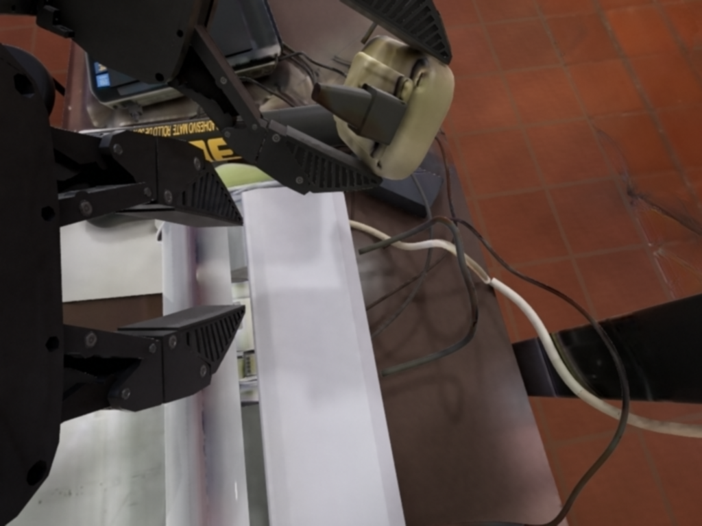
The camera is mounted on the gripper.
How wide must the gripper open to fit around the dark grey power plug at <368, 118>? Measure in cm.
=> 2.4 cm
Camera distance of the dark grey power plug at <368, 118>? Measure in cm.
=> 19.4 cm
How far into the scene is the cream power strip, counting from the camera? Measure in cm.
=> 20.2 cm
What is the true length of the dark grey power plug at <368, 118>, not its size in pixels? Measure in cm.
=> 5.1 cm
